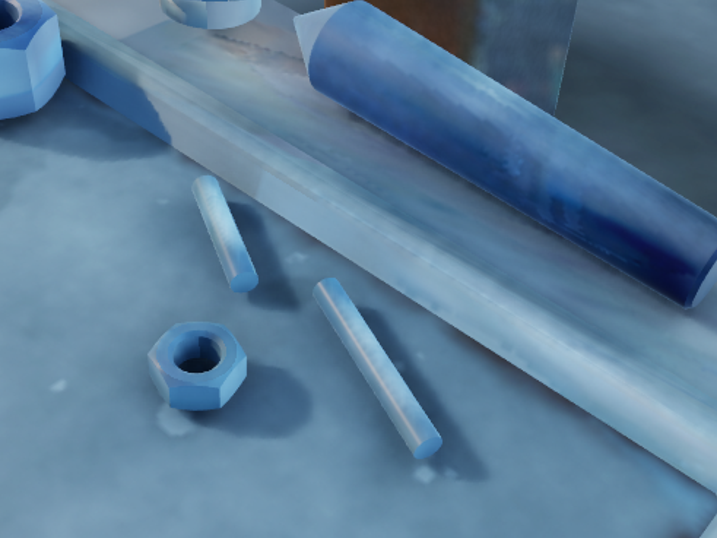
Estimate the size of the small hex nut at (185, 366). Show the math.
Actual size ≈ 1.5 cm
Edge pixels: (149, 366), (246, 366)
Apparent size = 246 − 149 = 97 px
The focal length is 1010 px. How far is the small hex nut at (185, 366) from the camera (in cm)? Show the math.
Depth = focal length × actual size / apparent size = 1010 × 1.5 / 97 = 15.6 cm
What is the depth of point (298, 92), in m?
0.218
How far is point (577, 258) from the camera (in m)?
0.191
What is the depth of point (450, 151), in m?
0.192
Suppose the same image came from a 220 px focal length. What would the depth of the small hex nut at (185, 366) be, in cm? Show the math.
Depth = focal length × actual size / apparent size = 220 × 1.5 / 97 = 3.4 cm
